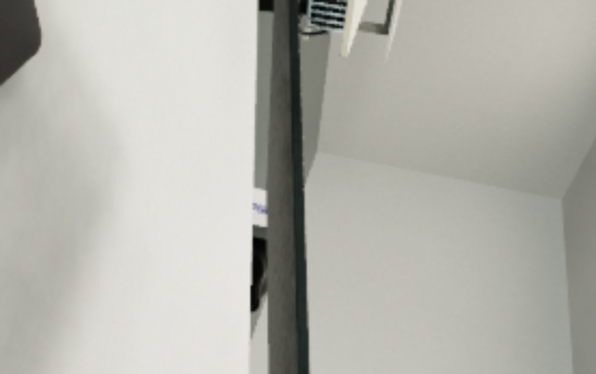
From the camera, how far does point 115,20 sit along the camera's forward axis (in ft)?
0.991

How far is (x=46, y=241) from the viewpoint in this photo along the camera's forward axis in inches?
10.58

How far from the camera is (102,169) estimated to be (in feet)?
1.030

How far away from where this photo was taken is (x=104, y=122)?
30.8cm

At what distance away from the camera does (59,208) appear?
0.276 m

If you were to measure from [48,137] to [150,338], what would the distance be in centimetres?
22.6

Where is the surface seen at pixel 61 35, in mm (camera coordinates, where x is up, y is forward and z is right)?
(61, 256, -99)

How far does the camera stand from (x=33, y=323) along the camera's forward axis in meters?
0.268

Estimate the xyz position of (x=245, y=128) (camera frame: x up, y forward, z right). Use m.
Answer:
(0.055, 0.616, -0.056)

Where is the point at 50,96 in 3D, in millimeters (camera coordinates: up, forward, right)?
(37, 255, -104)

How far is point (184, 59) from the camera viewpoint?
0.408 m

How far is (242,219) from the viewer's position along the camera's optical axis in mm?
692

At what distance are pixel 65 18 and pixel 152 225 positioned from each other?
0.173 meters

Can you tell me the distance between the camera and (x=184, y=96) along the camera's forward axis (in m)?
0.420
